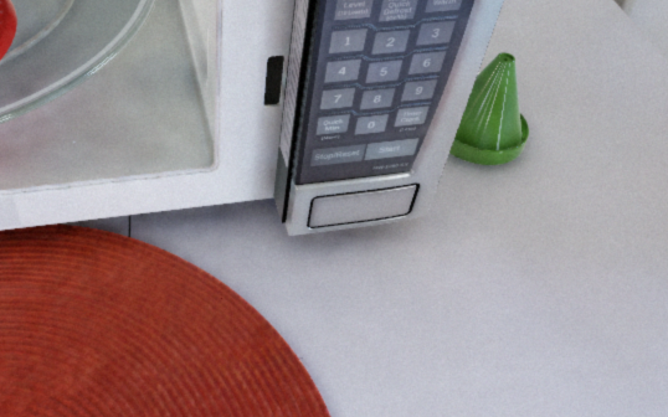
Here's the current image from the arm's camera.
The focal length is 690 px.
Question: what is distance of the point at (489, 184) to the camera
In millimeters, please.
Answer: 504 millimeters.

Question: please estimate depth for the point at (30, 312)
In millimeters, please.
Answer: Looks like 377 millimeters.

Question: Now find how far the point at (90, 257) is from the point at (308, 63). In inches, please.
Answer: Somewhere around 7.4 inches.

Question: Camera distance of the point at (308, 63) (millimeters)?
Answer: About 323 millimeters.

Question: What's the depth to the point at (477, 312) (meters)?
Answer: Its depth is about 0.430 meters.

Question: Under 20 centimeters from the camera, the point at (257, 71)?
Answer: No

